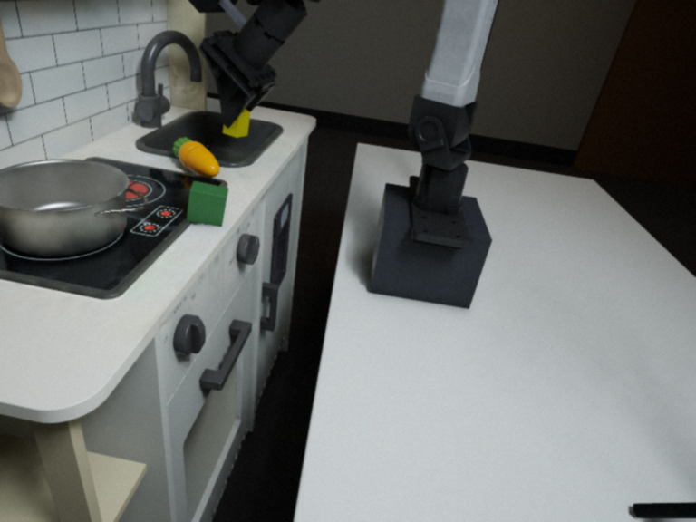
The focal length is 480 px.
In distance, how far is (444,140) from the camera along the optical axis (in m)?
0.58

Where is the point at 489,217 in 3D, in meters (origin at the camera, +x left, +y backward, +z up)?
(-0.285, -0.956, 0.088)

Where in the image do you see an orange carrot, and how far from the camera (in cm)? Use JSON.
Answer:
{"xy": [195, 159], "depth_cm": 62.5}

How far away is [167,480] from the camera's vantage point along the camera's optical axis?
0.49m

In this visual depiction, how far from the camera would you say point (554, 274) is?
2.586 feet

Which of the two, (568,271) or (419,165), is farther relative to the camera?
(419,165)

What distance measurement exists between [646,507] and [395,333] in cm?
29.9

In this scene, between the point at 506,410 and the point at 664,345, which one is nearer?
the point at 506,410

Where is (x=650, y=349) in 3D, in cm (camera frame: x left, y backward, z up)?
(-40.9, -64.4, -12.0)

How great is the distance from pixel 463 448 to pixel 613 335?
332mm

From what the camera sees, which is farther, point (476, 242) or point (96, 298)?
point (476, 242)

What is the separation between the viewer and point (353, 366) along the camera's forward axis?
53.7cm

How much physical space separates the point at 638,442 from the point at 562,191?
0.77 metres

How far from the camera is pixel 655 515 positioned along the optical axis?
409 mm

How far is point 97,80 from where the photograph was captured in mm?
685

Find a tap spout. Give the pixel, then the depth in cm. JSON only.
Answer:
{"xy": [159, 42], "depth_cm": 74.8}

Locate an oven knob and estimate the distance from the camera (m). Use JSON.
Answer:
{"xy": [191, 330], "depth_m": 0.466}

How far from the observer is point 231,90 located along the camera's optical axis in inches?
28.31

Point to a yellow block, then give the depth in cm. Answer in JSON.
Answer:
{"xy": [237, 127], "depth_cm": 75.2}

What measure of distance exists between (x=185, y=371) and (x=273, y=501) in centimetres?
46.7

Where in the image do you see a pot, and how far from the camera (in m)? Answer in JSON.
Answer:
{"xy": [77, 224], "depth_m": 0.423}

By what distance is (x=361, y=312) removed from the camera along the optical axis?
626 millimetres

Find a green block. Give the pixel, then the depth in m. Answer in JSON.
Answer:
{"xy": [199, 207], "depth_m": 0.520}
